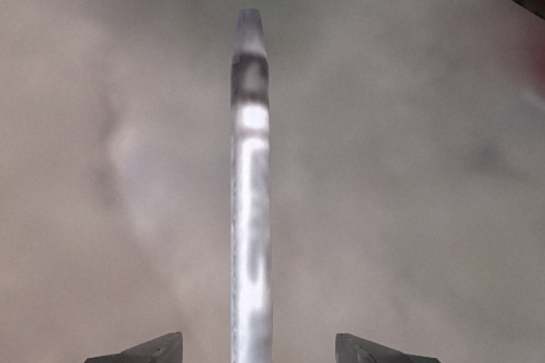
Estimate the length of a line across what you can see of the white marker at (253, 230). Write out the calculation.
Real span: about 1.0 cm
Endpoints: (230, 230), (270, 230)
Span in pixels = 270 - 230 = 40 px
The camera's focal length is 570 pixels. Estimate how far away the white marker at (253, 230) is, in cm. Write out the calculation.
Distance from the camera = focal length * real span / span in pixels = 570 * 1.0 / 40 = 14.2 cm
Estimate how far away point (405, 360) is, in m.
0.10
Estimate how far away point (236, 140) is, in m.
0.14
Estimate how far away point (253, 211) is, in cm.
14.2
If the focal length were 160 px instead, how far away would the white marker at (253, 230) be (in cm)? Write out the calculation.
Distance from the camera = focal length * real span / span in pixels = 160 * 1.0 / 40 = 4.0 cm
